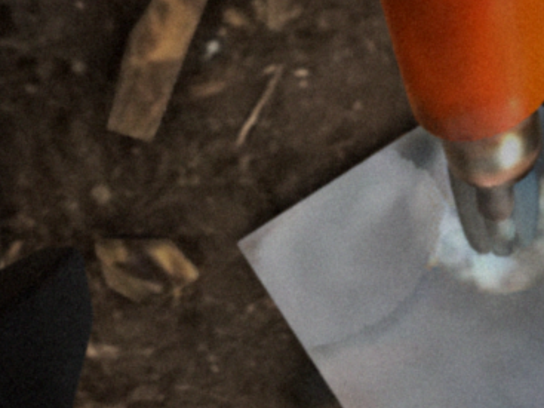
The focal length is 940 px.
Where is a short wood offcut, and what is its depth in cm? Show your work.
Location: (143, 51)
Edge pixels: (140, 17), (192, 37)
Apparent span = √((192 - 140)² + (37 - 17)²) = 56 px
True span ≈ 1.2 cm
Depth = focal length × true span / apparent span = 940 × 1.2 / 56 = 20.1 cm
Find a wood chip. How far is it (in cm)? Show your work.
Location: (168, 270)
Edge pixels: (97, 272), (198, 272)
Apparent span = 198 - 97 = 101 px
True span ≈ 2.6 cm
Depth = focal length × true span / apparent span = 940 × 2.6 / 101 = 24.2 cm
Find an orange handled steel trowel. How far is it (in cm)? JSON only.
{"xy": [449, 301], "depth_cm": 23.9}
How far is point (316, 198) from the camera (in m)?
0.233
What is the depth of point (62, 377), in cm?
10.0
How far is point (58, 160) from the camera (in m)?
0.235
